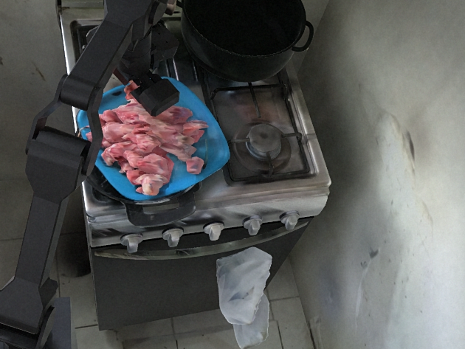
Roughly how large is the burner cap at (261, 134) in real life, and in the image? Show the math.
True span ≈ 6.7 cm
Endpoints: (253, 126), (276, 149)
Span in pixels = √((276 − 253)² + (149 − 126)²) = 33 px
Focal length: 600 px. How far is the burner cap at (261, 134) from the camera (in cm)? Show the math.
Distance from the camera = focal length × true span ÷ span in pixels = 600 × 6.7 ÷ 33 = 121.8 cm
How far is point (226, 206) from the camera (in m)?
1.189
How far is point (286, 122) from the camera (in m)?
1.309
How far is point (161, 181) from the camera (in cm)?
109.7
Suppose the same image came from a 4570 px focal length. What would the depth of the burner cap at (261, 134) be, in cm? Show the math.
Distance from the camera = focal length × true span ÷ span in pixels = 4570 × 6.7 ÷ 33 = 927.8 cm
